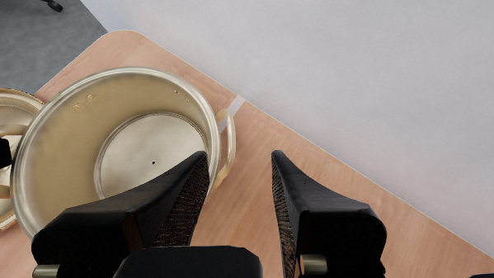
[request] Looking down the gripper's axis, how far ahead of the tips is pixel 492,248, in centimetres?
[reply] approximately 3.7 cm
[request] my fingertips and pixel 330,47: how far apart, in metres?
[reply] approximately 0.086 m
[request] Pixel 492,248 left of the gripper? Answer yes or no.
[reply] no
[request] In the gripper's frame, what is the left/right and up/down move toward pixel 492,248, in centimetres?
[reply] right by 25.3 cm; down by 13.0 cm
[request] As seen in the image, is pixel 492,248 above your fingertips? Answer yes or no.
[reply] no
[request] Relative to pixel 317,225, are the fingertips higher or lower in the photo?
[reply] higher
